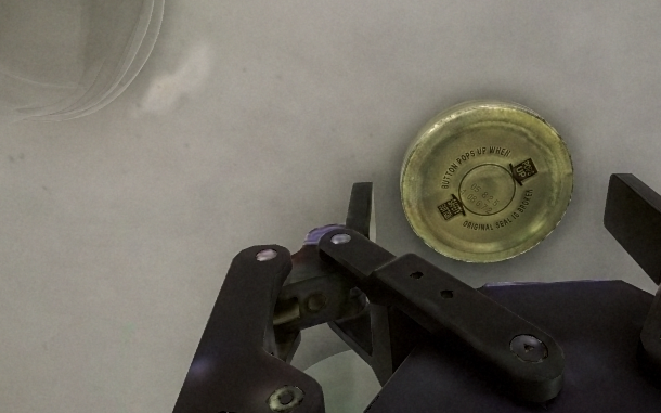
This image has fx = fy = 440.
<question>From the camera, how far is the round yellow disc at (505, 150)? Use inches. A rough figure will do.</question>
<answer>About 6 in.</answer>
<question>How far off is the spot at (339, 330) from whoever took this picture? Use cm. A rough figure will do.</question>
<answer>Its depth is about 12 cm.</answer>
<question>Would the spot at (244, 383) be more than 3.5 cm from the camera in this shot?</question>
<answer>Yes</answer>
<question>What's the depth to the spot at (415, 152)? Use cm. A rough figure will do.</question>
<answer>It's 16 cm away.</answer>
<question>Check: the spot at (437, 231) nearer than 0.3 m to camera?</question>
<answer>Yes</answer>
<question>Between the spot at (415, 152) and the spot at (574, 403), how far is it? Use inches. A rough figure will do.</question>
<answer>The distance is about 4 in.</answer>
